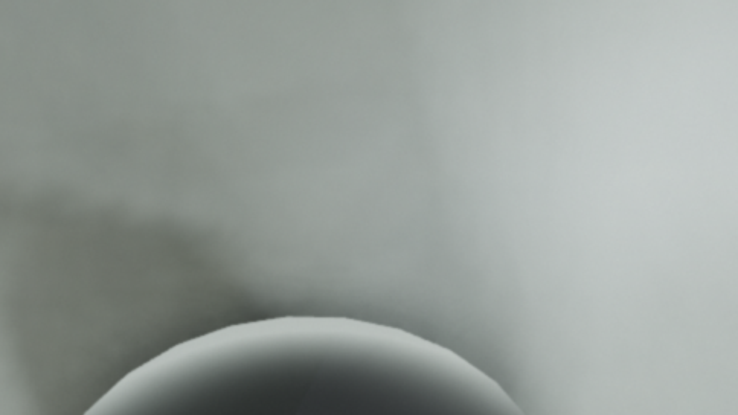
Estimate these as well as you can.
Tell me how far into the scene pixel x=234, y=363 sits, measured from the camera. approx. 7.4 centimetres
the depth at pixel x=336, y=379? approx. 7.0 centimetres
is pixel x=301, y=351 closer than 5 centimetres to the camera
True or false? false
Please estimate how far pixel x=301, y=351 lies from pixel x=212, y=402. approx. 0.9 centimetres
I'd like the distance from the camera to pixel x=212, y=402. approx. 6.9 centimetres
Find the depth of pixel x=232, y=411. approx. 6.7 centimetres
